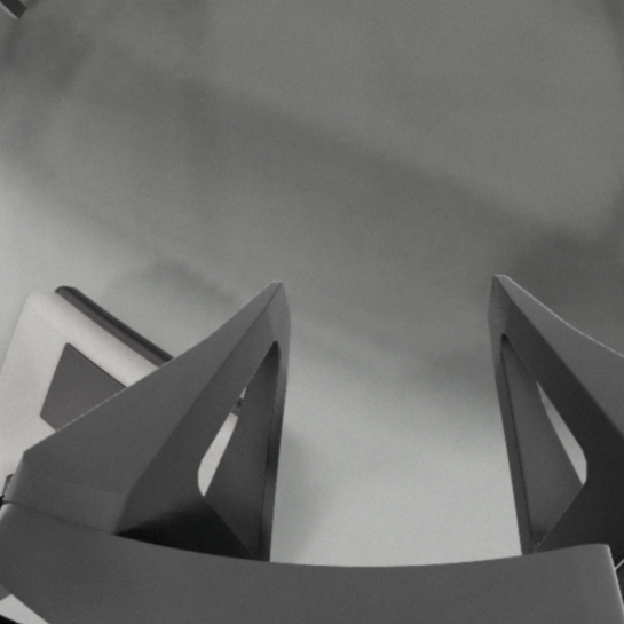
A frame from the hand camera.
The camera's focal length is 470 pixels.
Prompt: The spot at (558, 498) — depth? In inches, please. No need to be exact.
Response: 3 inches

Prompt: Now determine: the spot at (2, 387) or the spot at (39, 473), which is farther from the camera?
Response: The spot at (2, 387)

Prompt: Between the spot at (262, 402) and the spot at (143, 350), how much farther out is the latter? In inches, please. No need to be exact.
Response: 27 inches

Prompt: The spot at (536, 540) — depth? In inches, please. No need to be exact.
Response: 3 inches

